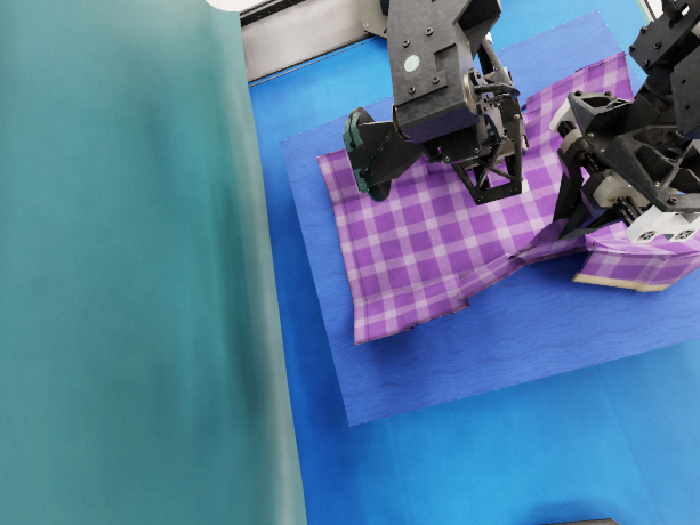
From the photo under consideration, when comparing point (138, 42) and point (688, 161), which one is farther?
point (138, 42)

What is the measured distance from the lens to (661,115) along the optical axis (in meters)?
0.269

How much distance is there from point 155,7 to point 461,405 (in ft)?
2.498

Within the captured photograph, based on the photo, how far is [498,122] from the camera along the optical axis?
0.276 meters

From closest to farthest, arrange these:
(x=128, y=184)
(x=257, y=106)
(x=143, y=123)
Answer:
(x=128, y=184) → (x=143, y=123) → (x=257, y=106)

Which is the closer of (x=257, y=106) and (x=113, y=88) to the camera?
(x=113, y=88)

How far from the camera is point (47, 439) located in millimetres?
298

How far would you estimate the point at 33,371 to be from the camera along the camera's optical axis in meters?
0.300

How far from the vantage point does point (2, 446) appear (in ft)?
0.883

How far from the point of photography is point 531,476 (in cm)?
50.3

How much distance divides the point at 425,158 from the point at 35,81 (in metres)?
0.426

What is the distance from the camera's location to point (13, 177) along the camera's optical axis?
0.323 meters

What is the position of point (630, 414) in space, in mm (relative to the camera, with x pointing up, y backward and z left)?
(-194, -491, -358)

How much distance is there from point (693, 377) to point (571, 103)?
1.297 feet

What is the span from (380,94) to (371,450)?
0.594m

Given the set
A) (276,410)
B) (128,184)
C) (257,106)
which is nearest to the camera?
(128,184)

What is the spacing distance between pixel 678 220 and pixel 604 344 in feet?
0.672

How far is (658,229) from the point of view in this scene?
0.901ft

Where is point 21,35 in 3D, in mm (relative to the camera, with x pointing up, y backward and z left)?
(215, -361, 313)

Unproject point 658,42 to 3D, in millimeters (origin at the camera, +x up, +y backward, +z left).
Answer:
(143, -249, -201)

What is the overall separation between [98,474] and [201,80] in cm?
61.5

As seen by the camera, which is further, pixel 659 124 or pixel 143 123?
pixel 143 123

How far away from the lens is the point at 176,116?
22.74 inches
